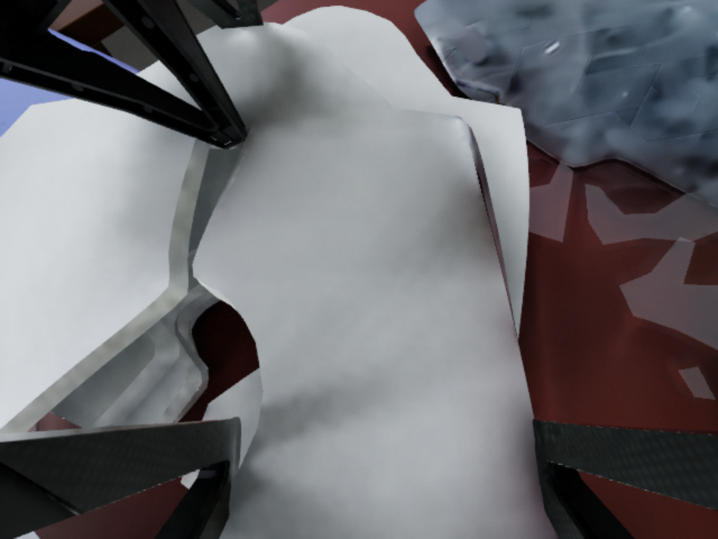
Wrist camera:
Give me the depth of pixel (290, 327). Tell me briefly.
Roughly 86 mm from the viewpoint.
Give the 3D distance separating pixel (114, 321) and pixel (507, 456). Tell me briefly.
Close to 120 mm.
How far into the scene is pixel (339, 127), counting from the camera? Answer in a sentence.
The depth is 119 mm.
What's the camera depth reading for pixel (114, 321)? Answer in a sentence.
Pixel (114, 321) sits about 87 mm away.
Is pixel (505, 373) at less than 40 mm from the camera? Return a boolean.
false
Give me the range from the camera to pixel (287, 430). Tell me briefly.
Close to 75 mm.
